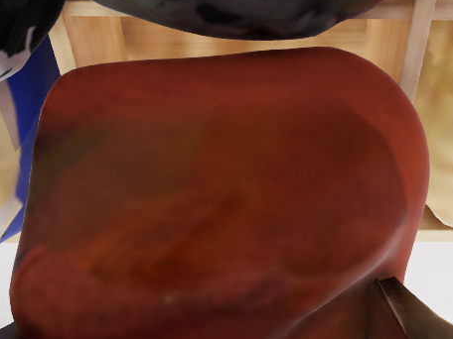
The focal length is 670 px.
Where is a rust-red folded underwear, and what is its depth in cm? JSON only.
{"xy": [316, 174], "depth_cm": 11.0}
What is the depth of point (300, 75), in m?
0.13
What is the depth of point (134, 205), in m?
0.11
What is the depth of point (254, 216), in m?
0.10
